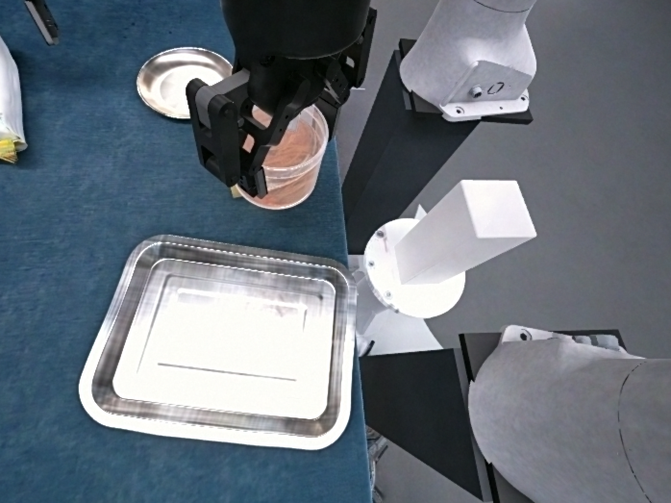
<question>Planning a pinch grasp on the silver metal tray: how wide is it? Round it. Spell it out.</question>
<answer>twenty-five centimetres</answer>
